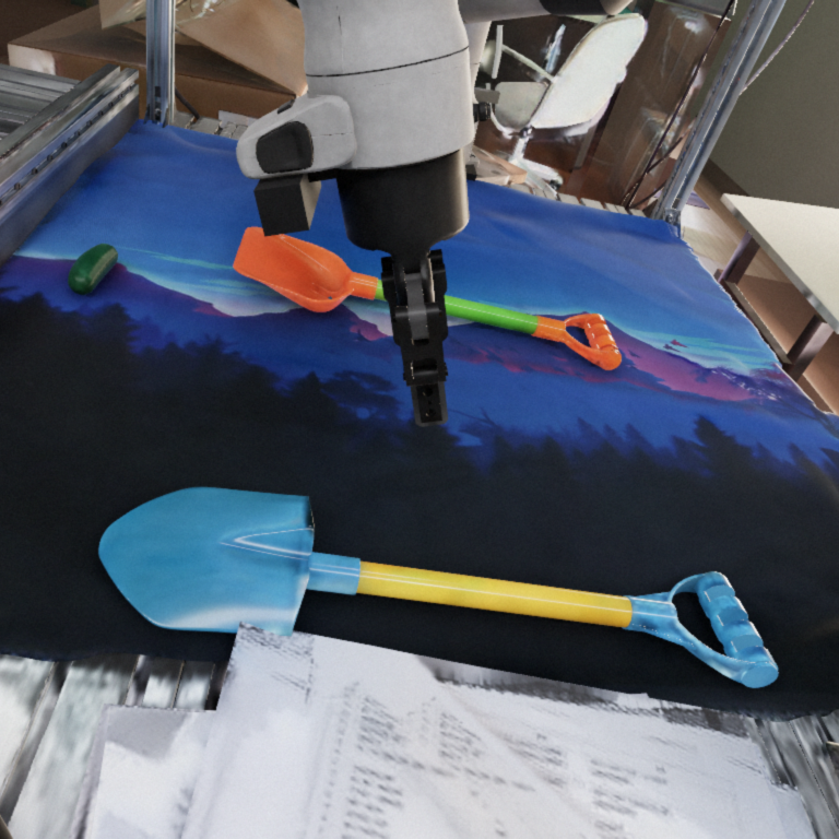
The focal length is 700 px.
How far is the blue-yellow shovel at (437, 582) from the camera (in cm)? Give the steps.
True size: about 40.5 cm
Edges: (98, 548), (747, 613)
Size in pixels = sqrt((747 - 98)^2 + (613 - 548)^2) = 652 px
Depth = focal length * true size / size in pixels = 700 * 40.5 / 652 = 43.5 cm
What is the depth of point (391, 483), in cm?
51.4
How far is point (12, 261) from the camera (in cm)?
63.9
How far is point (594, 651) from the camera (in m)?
0.430
